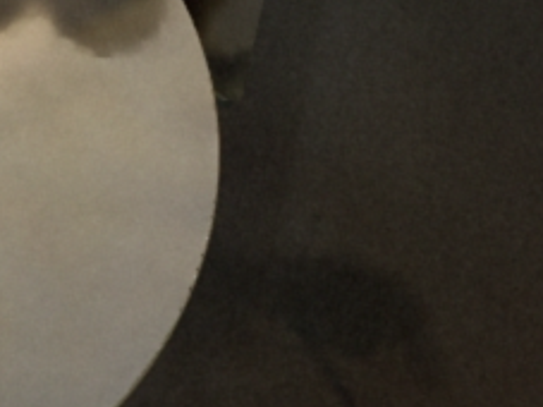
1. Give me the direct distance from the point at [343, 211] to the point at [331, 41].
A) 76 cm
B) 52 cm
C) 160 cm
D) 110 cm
B
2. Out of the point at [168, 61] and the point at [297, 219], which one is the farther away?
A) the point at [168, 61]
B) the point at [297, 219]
B
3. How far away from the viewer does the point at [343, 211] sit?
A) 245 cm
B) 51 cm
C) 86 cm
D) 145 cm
A
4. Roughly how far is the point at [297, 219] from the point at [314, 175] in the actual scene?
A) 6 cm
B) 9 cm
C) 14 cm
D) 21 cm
C
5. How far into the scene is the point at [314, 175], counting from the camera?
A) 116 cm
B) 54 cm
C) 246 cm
C
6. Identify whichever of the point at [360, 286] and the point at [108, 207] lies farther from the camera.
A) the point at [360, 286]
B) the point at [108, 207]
A
